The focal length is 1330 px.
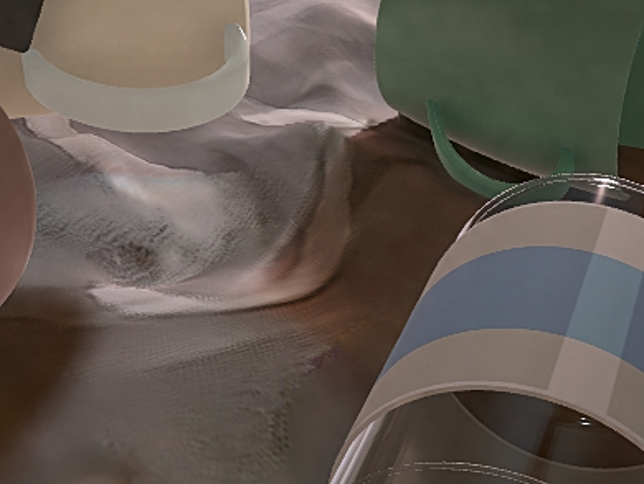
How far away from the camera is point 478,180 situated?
1.361 ft

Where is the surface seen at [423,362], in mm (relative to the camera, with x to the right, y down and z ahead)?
(20, 23, 261)

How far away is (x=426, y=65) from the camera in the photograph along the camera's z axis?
1.411 feet

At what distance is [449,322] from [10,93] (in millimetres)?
145

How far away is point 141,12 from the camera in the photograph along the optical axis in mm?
343

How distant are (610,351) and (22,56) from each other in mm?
171

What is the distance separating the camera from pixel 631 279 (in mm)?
277

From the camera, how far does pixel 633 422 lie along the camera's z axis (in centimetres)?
24.2

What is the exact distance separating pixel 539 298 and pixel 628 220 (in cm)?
4.1

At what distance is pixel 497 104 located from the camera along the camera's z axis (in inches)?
16.52

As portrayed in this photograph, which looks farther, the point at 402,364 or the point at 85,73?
the point at 85,73

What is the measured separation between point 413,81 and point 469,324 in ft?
0.610

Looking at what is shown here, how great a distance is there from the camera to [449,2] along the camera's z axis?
0.421 meters

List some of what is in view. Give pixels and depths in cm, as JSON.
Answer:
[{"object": "green mug", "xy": [516, 71], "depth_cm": 41.0}]

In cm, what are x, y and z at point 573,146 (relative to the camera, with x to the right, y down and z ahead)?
(7.8, -3.0, 41.3)

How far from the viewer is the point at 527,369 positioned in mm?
247
